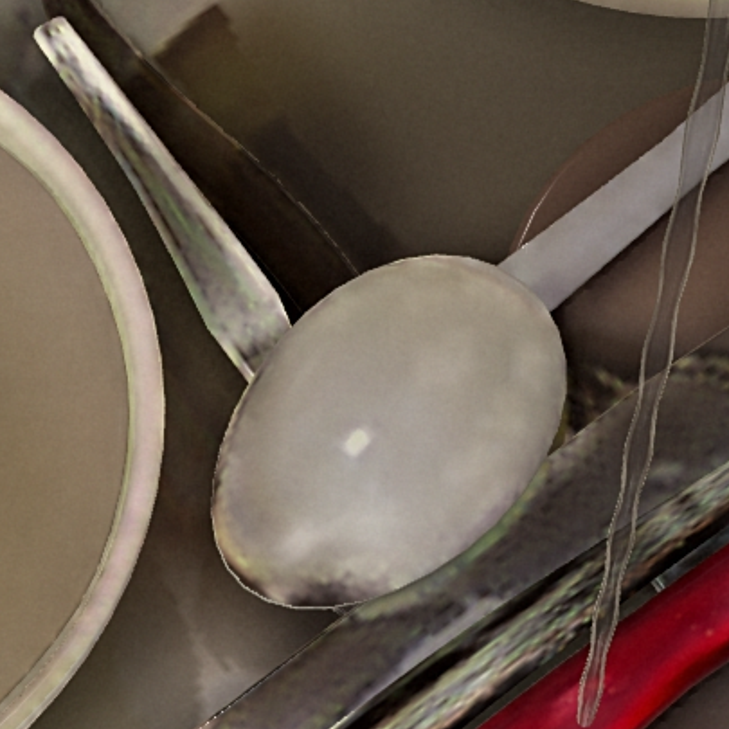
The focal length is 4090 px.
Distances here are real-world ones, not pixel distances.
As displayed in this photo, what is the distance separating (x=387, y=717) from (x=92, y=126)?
0.324 ft

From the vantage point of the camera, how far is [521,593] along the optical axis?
53.0cm

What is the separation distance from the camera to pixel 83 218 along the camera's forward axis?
508 millimetres

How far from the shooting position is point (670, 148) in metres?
0.559

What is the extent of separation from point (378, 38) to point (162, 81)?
31 mm

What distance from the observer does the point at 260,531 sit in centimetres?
52.6

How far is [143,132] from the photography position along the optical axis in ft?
1.813

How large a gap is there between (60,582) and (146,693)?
0.047 m

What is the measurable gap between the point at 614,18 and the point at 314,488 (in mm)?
92

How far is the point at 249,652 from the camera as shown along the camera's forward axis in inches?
21.04

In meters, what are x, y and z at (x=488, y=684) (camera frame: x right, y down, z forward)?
(0.016, 0.041, 0.522)

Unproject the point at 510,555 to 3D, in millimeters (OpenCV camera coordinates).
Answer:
(19, 25, 533)

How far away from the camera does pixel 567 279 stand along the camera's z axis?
0.548m

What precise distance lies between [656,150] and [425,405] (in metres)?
0.055

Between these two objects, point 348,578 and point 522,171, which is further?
point 522,171

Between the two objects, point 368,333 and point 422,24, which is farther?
point 422,24

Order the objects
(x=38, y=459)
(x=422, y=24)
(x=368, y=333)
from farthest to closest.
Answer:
1. (x=422, y=24)
2. (x=368, y=333)
3. (x=38, y=459)

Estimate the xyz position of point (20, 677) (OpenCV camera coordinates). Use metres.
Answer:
(-0.040, 0.037, 0.483)

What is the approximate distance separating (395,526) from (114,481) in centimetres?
4.7

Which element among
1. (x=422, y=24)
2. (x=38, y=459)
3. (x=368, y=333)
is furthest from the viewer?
(x=422, y=24)

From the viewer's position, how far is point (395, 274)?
0.542 m

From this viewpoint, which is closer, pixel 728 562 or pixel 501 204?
pixel 728 562

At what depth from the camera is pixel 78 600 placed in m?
0.488
